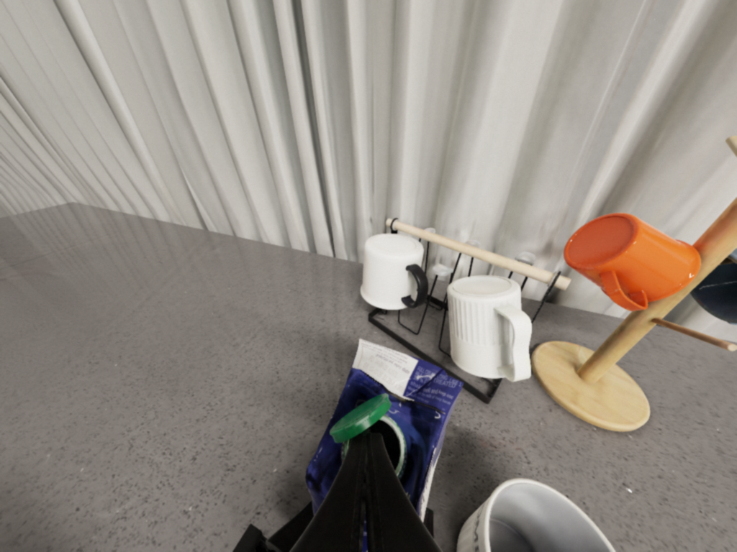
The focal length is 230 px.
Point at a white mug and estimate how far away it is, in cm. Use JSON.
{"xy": [383, 281], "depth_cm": 32.1}
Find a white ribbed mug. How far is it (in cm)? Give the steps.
Location: (490, 351)
Endpoints: (487, 275), (493, 378)
Size in the image = √((493 - 487)² + (378 - 275)²) = 103 px
Actual size ≈ 11.8 cm
Depth = focal length · actual size / size in the image = 230 · 11.8 / 103 = 26.3 cm
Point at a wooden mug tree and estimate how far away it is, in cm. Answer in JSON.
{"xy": [571, 384], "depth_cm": 31.7}
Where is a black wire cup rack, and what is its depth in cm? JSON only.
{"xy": [468, 249], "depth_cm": 29.7}
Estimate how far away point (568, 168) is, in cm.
34.3
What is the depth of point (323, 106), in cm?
41.3
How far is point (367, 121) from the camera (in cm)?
41.8
